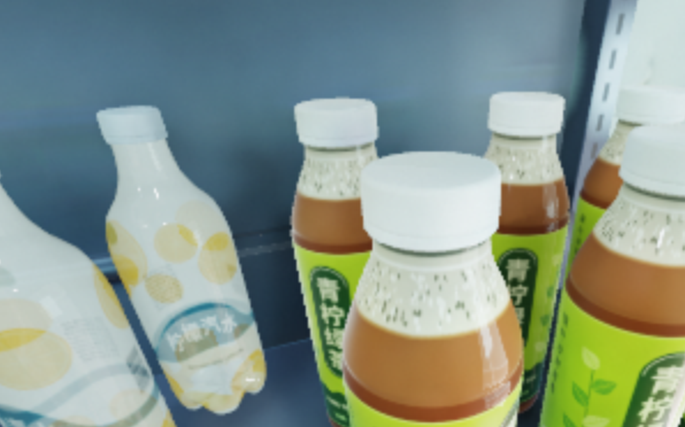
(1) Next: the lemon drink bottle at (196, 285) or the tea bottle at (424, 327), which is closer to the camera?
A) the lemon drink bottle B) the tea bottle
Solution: B
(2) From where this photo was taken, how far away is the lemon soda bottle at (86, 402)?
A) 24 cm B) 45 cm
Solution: A
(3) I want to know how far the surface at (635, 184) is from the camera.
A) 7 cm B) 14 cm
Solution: B
